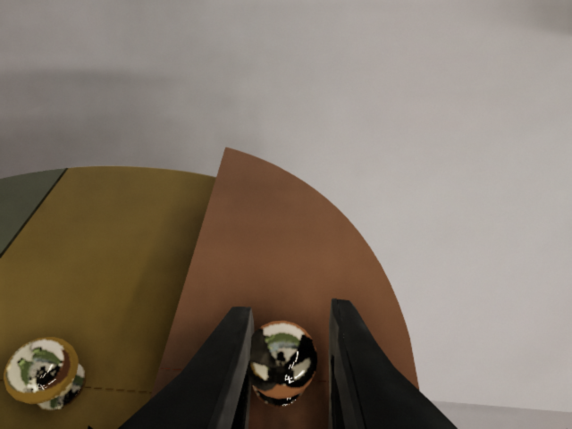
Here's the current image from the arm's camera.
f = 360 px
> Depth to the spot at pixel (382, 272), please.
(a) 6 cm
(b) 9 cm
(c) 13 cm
(c) 13 cm
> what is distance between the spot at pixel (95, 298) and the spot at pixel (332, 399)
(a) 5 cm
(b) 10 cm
(b) 10 cm
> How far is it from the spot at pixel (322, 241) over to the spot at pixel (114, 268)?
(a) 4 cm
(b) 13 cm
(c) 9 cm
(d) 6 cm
(c) 9 cm
